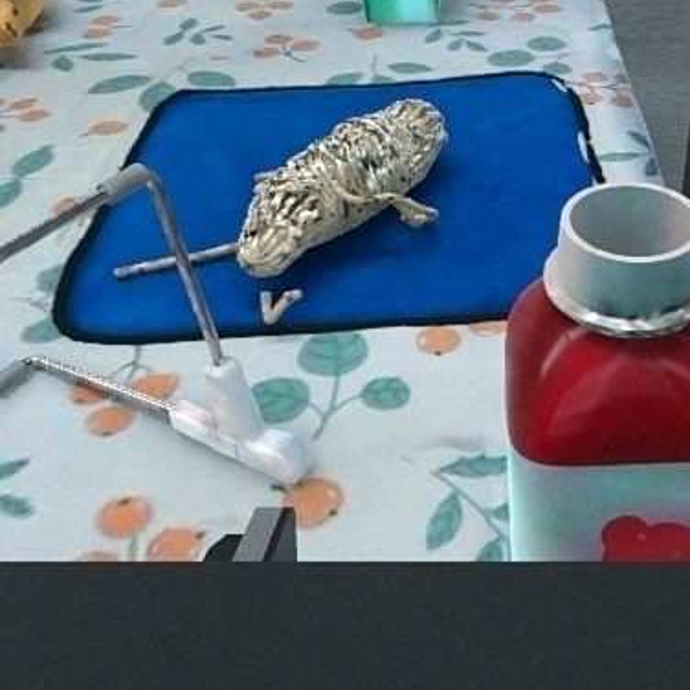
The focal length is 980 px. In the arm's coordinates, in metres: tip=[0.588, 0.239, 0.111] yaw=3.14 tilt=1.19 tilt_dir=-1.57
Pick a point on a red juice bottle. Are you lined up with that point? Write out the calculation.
Red juice bottle: pixel (577, 362)
Spot straight below the gripper: below the picture
Gap right in the picture ≈ 0.016 m
Gap up in the picture ≈ 0.045 m
Picture right, in the arm's axes = (cos(yaw), sin(yaw)) = (cos(3.14), sin(3.14)) = (-1.000, 0.002)
Picture up, in the arm's axes = (-sin(yaw), cos(yaw)) = (-0.002, -1.000)
Move = gap right × picture right + gap up × picture up = 0.016 × (-1.000, 0.002) + 0.045 × (-0.002, -1.000) = (-0.016, -0.045) m
New position = tip + move = (0.588, 0.239) + (-0.016, -0.045) = (0.572, 0.194) m
Length of the move = √((-0.016)² + (-0.045)²) = 0.048 m
Lined up (within 0.02 m)? 0.048 ≥ 0.02, so no
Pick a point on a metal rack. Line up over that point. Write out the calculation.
Metal rack: pixel (272, 448)
Spot straight below the gripper: below the picture
Gap right in the picture ≈ -0.091 m
Gap up in the picture ≈ 0.154 m
Picture right, in the arm's axes = (cos(yaw), sin(yaw)) = (cos(3.14), sin(3.14)) = (-1.000, 0.002)
Picture up, in the arm's axes = (-sin(yaw), cos(yaw)) = (-0.002, -1.000)
Move = gap right × picture right + gap up × picture up = -0.091 × (-1.000, 0.002) + 0.154 × (-0.002, -1.000) = (0.091, -0.154) m
New position = tip + move = (0.588, 0.239) + (0.091, -0.154) = (0.679, 0.085) m
Length of the move = √(0.091² + (-0.154)²) = 0.179 m
Lined up to begin with (within 0.02 m)? 0.179 ≥ 0.02, so no
